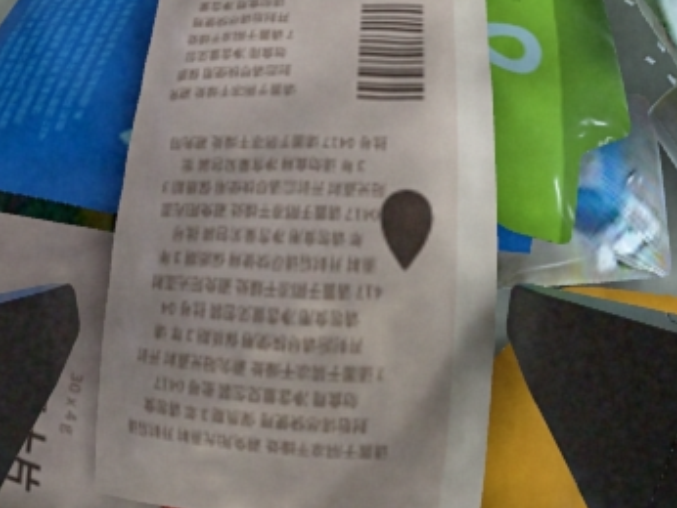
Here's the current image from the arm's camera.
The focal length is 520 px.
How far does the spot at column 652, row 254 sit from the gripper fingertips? 95 mm.
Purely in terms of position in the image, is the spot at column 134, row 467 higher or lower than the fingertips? Lower.
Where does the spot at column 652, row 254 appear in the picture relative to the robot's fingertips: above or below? Above.
